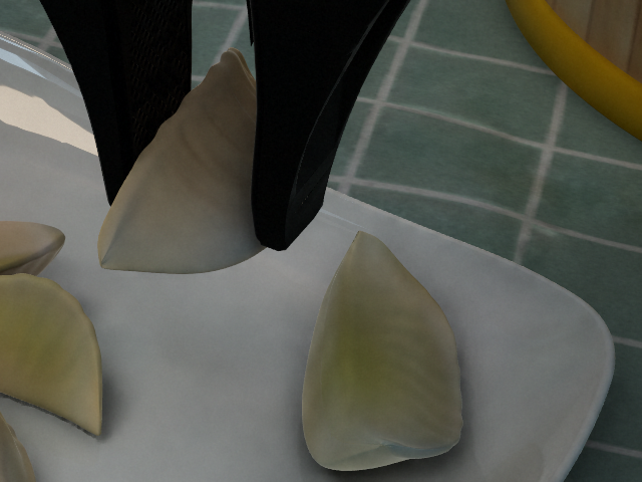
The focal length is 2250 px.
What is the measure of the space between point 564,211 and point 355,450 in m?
0.14

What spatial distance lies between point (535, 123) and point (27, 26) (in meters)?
0.14

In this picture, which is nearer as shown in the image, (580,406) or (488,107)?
(580,406)

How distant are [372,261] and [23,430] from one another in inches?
3.32

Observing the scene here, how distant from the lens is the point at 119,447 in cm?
48.0

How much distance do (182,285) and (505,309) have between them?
0.253 ft

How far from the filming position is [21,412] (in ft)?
1.59

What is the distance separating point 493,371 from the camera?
50.0 centimetres

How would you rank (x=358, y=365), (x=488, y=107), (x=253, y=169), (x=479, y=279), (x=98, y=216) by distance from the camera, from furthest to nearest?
(x=488, y=107) > (x=98, y=216) > (x=479, y=279) > (x=358, y=365) > (x=253, y=169)

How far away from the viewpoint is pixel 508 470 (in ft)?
1.55

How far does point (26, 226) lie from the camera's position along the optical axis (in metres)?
0.50

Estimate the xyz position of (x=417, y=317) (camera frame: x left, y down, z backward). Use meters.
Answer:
(-0.021, 0.017, -0.496)

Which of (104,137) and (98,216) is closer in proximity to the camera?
(104,137)

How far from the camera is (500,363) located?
0.50 meters

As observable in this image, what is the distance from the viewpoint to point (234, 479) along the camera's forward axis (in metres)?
0.47

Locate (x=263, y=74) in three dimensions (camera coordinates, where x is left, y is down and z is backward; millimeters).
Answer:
(10, -29, -394)

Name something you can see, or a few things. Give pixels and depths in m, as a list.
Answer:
- green dumpling (355, 362): 0.473 m

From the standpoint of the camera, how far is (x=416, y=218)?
561mm
